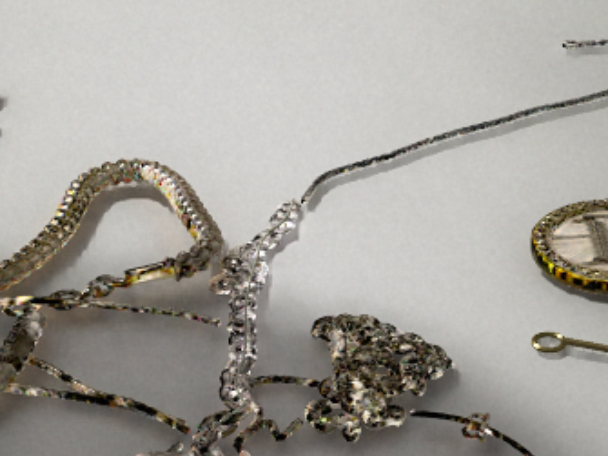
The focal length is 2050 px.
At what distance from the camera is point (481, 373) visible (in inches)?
11.22

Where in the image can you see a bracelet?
(15, 269)

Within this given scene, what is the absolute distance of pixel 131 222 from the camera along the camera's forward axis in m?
0.33

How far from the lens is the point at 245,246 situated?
316 mm

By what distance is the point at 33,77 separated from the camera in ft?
1.23

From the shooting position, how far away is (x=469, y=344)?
0.29 m

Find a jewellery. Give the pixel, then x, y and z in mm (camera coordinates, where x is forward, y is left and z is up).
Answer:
[369,356], at (283, -9, -18)

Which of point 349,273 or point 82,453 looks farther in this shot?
point 349,273

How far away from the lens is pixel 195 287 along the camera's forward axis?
0.31 m

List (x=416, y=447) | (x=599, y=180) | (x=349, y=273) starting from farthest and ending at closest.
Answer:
(x=599, y=180) → (x=349, y=273) → (x=416, y=447)

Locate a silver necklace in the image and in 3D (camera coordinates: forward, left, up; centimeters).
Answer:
(222, 416), at (27.2, 1.1, -2.5)

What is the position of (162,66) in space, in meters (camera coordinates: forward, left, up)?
(0.378, 0.026, 0.030)

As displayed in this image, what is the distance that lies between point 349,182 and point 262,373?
5.7cm

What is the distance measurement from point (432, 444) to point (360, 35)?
13.2 centimetres

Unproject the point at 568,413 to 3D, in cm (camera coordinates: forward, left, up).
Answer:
(27.6, -3.6, -2.5)

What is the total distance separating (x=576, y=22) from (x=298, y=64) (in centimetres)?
5.4

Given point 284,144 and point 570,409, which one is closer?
point 570,409

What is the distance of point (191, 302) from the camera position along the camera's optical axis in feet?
1.00

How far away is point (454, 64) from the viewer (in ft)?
1.22

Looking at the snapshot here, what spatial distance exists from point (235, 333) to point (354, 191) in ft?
0.16
